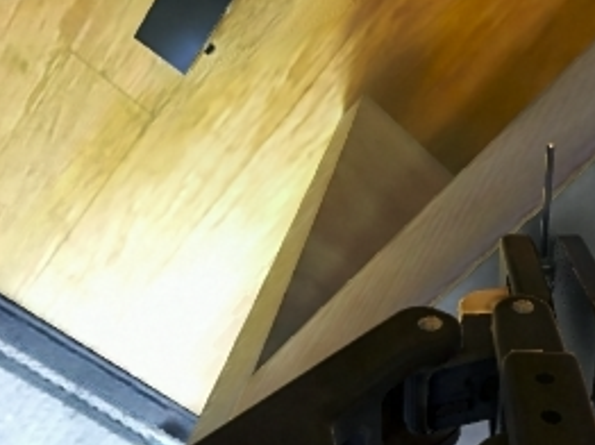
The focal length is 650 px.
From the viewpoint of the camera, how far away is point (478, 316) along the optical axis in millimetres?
128

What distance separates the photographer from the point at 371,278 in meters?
0.241

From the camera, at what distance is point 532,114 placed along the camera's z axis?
21.5 centimetres

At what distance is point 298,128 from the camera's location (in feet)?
3.096

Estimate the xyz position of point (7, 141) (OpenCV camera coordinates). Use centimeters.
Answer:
(-40.2, -11.0, 103.1)

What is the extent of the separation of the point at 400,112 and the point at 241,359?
2.077 feet

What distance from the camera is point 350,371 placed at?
105 mm

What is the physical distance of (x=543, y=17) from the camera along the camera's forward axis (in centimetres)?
82.7

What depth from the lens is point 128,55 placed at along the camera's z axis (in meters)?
0.950

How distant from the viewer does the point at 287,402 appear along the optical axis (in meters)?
0.099

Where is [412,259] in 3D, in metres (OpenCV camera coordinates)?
(0.039, 0.013, 0.215)

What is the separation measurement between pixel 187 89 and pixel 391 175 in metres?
0.378

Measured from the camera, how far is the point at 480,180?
8.39 inches

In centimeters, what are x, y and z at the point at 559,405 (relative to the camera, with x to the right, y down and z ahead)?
(3.6, 2.5, 8.4)
